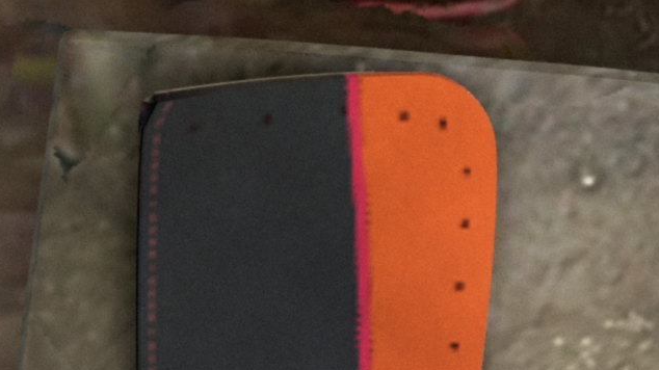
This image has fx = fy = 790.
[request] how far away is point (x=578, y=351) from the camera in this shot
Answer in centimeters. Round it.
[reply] Around 16 centimeters.
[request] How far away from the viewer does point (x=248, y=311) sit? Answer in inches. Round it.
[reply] 6 inches from the camera.
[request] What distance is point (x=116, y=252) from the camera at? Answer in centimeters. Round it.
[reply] 16 centimeters or so.
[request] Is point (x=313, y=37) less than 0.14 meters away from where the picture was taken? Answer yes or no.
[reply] No.
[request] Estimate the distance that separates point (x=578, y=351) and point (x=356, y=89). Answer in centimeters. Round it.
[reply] Roughly 7 centimeters in a straight line.
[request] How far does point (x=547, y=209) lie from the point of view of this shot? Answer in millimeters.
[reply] About 160 millimeters.
